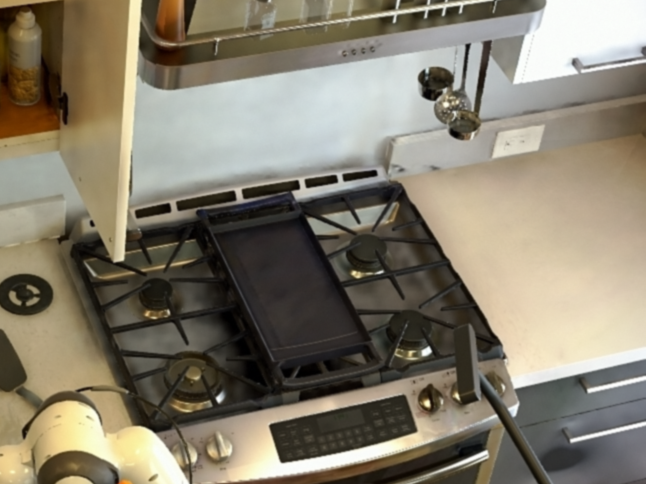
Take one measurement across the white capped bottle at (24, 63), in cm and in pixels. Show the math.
Real span ≈ 5.6 cm
Edges: (9, 63), (40, 64)
Apparent span = √((40 − 9)² + (64 − 63)²) = 31 px
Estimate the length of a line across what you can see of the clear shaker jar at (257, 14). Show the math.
Real span ≈ 5.0 cm
Edges: (246, 13), (275, 16)
Apparent span = √((275 − 246)² + (16 − 13)²) = 29 px
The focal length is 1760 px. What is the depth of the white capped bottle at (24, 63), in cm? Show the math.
Distance from the camera = focal length × real span ÷ apparent span = 1760 × 5.6 ÷ 31 = 317.9 cm
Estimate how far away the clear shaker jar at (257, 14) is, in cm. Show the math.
Distance from the camera = focal length × real span ÷ apparent span = 1760 × 5.0 ÷ 29 = 303.4 cm
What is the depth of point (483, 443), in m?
3.639
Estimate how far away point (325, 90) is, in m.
3.780
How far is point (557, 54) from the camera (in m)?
3.461
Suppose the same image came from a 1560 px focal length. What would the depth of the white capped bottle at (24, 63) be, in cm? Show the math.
Distance from the camera = focal length × real span ÷ apparent span = 1560 × 5.6 ÷ 31 = 281.8 cm
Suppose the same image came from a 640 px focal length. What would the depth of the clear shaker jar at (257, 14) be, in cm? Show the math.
Distance from the camera = focal length × real span ÷ apparent span = 640 × 5.0 ÷ 29 = 110.3 cm
